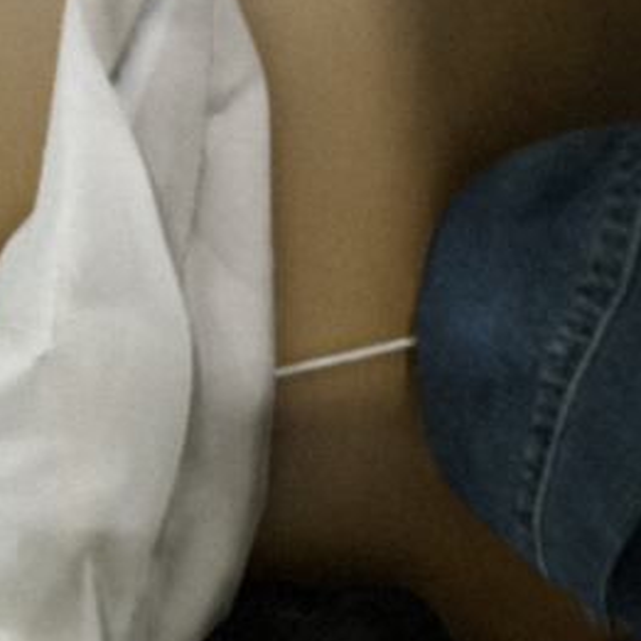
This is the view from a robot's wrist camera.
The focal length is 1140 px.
1. Along the viewing direction, how far away is point x=104, y=470? Use a full sentence.
Point x=104, y=470 has a depth from the camera of 35.5cm.
2. Point x=396, y=507 and point x=234, y=128: which of them is farther from the lens? Use a full sentence.
Of the pair point x=396, y=507 and point x=234, y=128, the one farther out is point x=396, y=507.
3. Who's farther from the camera here, point x=155, y=151 or point x=381, y=244? Use a full sentence.
Measured from the camera, the farther of point x=155, y=151 and point x=381, y=244 is point x=381, y=244.
